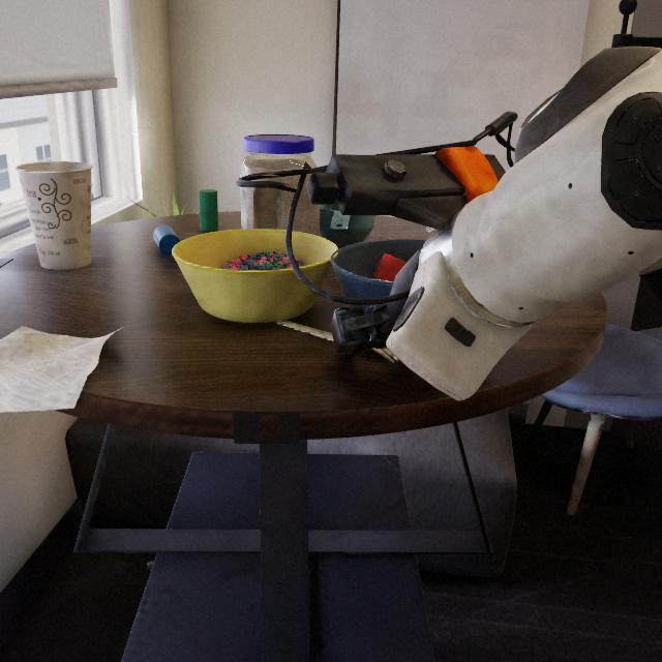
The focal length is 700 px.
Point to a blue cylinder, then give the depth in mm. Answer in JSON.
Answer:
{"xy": [161, 236], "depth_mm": 947}

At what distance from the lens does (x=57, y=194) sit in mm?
837

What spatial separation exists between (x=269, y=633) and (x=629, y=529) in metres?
1.736

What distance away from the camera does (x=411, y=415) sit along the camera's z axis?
0.559 metres

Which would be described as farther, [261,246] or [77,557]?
[77,557]

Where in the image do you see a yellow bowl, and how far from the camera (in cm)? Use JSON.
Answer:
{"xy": [261, 289], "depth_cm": 67.8}

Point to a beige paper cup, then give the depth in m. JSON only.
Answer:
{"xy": [63, 246], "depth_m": 0.866}

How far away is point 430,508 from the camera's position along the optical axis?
5.887 ft

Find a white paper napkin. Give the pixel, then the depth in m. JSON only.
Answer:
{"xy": [26, 357], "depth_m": 0.612}

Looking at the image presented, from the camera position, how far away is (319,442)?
1.833 metres

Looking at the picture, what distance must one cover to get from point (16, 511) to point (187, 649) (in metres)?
1.017

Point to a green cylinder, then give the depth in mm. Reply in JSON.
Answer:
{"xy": [209, 209], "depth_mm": 1080}

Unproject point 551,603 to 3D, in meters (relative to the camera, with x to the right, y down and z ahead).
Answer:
(0.584, 0.721, 1.855)

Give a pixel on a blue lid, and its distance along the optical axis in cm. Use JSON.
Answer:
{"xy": [286, 147], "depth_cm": 89.2}

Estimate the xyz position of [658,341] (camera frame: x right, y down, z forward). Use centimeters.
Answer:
(107.1, 3.6, 229.5)

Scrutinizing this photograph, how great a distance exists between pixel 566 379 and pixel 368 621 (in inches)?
17.85

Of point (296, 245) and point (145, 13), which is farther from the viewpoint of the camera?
point (145, 13)

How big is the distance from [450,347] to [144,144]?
206.9cm

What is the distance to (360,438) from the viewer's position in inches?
72.43

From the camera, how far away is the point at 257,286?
675 mm

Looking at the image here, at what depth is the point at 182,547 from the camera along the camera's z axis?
3.393 feet

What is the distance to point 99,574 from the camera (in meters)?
1.909

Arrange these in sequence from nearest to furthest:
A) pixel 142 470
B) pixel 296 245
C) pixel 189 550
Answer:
pixel 296 245
pixel 189 550
pixel 142 470
